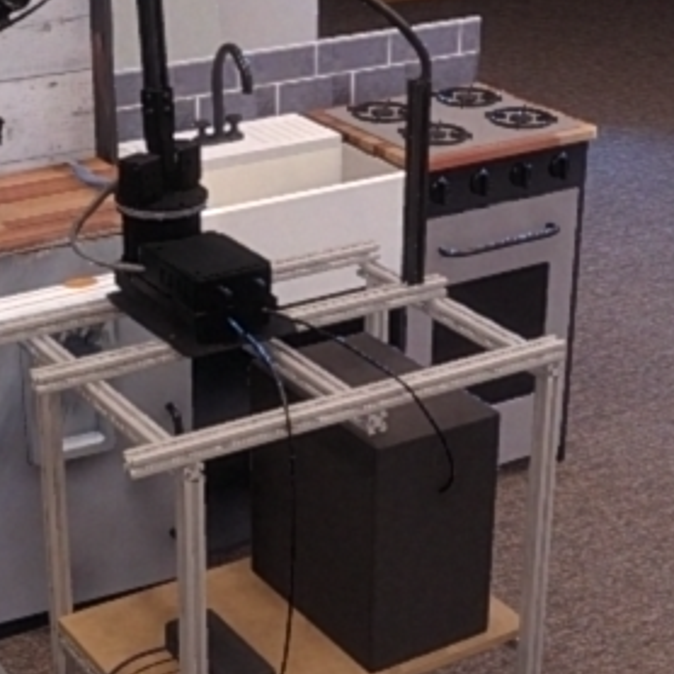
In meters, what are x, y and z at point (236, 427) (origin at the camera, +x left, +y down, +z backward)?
(0.090, 0.082, -1.532)

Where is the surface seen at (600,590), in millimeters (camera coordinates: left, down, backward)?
(-346, 334, -2258)

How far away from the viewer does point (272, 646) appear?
5.994 ft

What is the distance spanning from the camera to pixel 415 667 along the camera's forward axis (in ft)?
5.894

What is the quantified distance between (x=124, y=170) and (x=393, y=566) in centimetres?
48.4

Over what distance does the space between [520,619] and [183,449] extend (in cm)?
53.0

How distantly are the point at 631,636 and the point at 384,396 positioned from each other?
2.349 feet

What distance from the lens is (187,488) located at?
4.977 feet

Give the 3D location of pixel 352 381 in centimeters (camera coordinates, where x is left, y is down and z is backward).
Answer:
(-1.7, 4.7, -180.8)

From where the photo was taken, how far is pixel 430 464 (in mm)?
1716

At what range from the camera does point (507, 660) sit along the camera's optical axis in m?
2.106

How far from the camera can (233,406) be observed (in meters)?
2.299

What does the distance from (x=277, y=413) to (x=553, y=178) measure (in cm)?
93.4

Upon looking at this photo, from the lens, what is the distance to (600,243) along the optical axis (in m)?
3.453

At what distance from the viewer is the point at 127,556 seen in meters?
2.165

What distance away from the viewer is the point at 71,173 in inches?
85.13
